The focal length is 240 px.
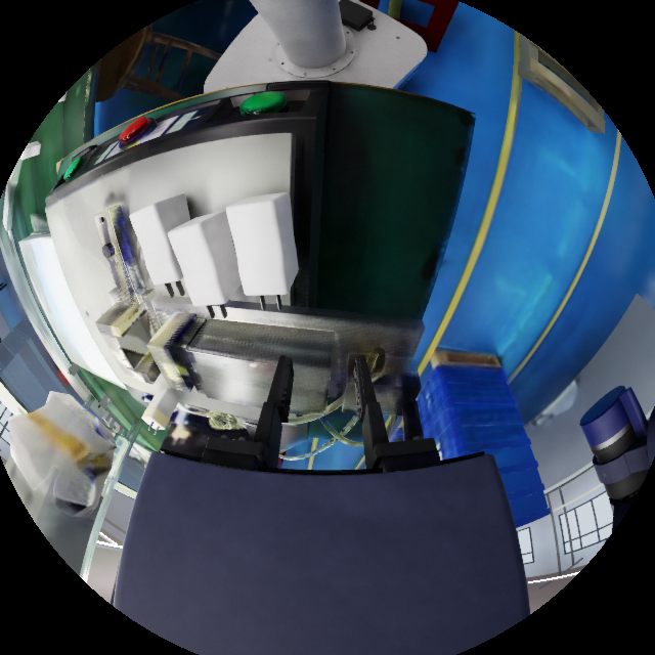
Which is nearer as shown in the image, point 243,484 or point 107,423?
point 243,484

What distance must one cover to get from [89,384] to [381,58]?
1.865 metres

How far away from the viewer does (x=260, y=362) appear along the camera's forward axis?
7.01 inches

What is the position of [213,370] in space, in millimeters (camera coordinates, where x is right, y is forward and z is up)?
(-99, 192, -38)

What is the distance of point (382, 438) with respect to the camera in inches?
3.76

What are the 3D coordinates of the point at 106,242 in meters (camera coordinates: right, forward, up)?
(-0.219, 0.159, 0.085)

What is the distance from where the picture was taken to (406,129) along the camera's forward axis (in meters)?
0.177

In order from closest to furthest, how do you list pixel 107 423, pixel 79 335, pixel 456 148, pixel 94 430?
pixel 94 430, pixel 456 148, pixel 79 335, pixel 107 423

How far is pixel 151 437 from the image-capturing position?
107.3 centimetres

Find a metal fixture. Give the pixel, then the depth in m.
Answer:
(125,331), 0.182 m

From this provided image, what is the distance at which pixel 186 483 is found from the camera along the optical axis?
6.5cm

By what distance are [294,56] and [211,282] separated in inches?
28.57

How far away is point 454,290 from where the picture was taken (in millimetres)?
1195

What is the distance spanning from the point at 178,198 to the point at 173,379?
0.162m

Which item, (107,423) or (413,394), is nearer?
(413,394)

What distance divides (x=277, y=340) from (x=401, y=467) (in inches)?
5.72

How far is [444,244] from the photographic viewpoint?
25.0 cm

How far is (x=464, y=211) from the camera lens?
931 mm
